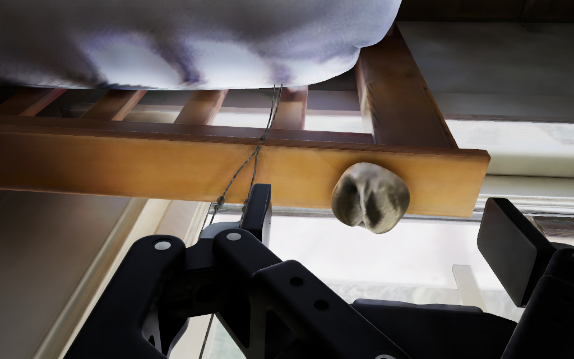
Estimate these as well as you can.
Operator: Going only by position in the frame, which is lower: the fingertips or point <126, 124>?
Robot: the fingertips
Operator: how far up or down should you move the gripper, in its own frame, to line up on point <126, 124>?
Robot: 3.9 cm down
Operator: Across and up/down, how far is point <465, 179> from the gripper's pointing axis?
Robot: 10.7 cm to the right / 6.3 cm down
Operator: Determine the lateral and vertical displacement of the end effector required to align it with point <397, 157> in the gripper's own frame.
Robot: 4.8 cm to the right / 4.4 cm down
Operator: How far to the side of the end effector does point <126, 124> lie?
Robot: 20.4 cm to the left
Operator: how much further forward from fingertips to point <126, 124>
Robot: 24.2 cm
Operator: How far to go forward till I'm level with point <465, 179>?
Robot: 17.7 cm
